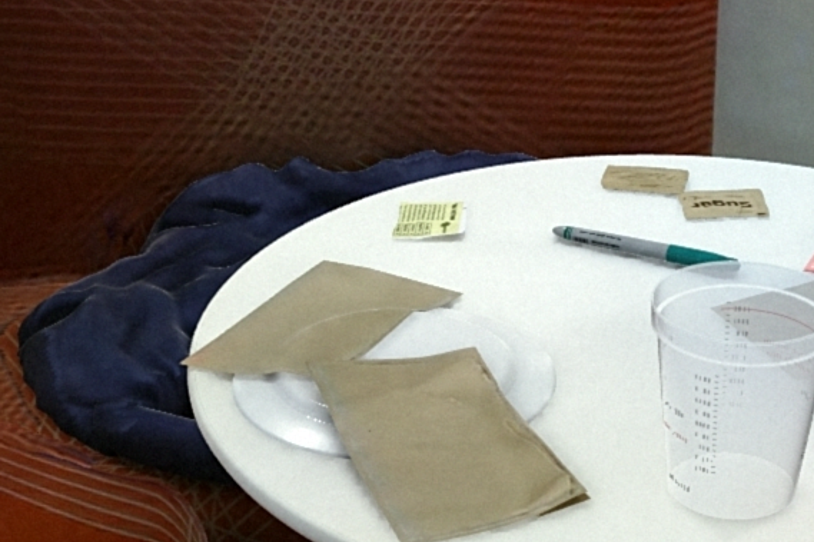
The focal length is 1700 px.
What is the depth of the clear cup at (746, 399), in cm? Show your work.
Actual size ~ 13.6 cm
Endpoints: (746, 261), (746, 521)
Size in the image = 521 - 261 = 260 px
Depth = focal length * actual size / size in the image = 1700 * 13.6 / 260 = 88.9 cm
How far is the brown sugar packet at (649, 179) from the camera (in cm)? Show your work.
Actual size ~ 6.3 cm
Endpoints: (602, 176), (686, 182)
Size in the image = sqrt((686 - 602)**2 + (182 - 176)**2) = 84 px
Depth = focal length * actual size / size in the image = 1700 * 6.3 / 84 = 127.5 cm
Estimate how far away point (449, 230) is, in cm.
117.7
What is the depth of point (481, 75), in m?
1.849
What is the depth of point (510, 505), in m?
0.881
